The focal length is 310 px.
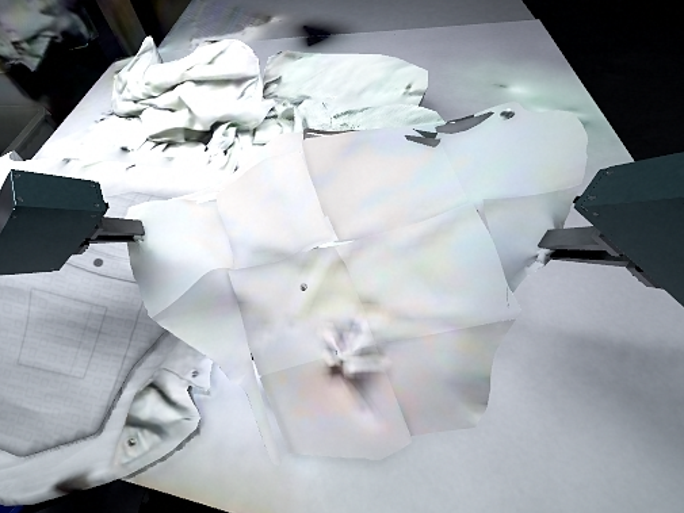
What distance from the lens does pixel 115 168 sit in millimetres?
549

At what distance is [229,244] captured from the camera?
0.45 meters

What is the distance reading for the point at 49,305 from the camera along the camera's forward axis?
1.433ft

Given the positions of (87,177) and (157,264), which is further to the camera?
(87,177)

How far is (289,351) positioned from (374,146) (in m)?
0.30

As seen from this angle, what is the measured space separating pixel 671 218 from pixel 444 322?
209 millimetres

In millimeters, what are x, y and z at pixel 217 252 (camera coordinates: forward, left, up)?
(428, 186, 5)

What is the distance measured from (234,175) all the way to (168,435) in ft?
1.30

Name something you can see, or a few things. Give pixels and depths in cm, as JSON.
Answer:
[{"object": "crumpled white garment", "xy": [191, 114], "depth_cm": 63.1}, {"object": "white cloth", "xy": [369, 355], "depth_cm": 43.2}]

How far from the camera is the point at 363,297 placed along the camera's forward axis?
1.432 ft

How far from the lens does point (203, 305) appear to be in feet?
1.36

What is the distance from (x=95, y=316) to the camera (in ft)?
1.52

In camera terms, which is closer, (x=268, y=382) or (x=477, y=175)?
(x=477, y=175)

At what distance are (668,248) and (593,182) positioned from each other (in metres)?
0.06

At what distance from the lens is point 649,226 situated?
0.908 feet

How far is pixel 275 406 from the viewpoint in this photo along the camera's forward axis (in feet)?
1.47

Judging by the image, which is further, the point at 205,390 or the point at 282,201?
the point at 205,390

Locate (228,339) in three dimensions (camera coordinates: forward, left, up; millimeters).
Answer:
(427, 164, -117)
